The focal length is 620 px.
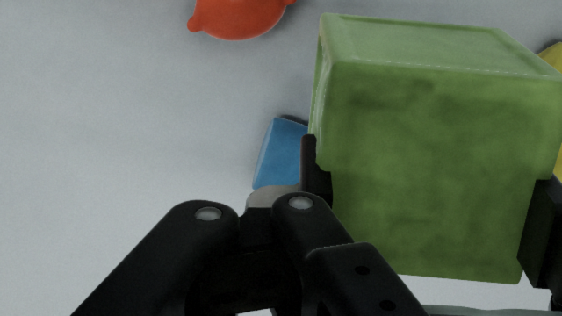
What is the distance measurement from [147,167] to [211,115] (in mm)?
57

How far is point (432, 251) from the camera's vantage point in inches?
6.09

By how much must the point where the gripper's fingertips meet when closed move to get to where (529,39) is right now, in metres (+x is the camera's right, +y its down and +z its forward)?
(0.109, -0.071, 0.185)

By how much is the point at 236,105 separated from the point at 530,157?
25.7cm

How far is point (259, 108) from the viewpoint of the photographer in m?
0.38

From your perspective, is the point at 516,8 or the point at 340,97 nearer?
the point at 340,97

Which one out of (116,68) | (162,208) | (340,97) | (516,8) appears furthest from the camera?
(162,208)

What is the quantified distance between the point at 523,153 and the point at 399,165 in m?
0.03

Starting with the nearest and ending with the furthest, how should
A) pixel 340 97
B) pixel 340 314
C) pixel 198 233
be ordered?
pixel 340 314, pixel 198 233, pixel 340 97

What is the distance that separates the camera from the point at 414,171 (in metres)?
0.14

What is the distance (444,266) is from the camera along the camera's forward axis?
155 millimetres

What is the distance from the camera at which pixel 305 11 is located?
1.167 feet

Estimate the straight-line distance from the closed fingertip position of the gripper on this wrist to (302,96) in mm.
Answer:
211

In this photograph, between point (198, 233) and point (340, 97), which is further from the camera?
point (340, 97)

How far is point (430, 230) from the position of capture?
15.2cm

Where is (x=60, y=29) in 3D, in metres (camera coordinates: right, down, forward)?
(-0.131, -0.076, 0.366)

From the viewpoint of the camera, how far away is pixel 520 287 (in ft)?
1.42

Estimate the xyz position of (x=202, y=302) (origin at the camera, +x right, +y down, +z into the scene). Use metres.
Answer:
(-0.015, 0.028, 0.120)

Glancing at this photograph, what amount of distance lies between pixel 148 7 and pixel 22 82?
0.314ft

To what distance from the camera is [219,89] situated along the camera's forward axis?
37.8cm

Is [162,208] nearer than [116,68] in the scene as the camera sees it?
No

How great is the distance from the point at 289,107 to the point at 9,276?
0.795 feet

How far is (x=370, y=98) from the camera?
0.14 meters

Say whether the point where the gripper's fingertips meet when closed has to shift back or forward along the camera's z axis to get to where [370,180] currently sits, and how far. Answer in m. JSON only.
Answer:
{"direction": "back", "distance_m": 0.026}

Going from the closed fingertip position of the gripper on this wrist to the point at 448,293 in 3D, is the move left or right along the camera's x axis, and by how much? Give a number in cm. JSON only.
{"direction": "right", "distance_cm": 8.3}

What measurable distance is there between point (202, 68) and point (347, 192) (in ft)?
0.79

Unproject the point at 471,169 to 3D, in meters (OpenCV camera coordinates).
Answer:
(0.045, 0.003, 0.145)
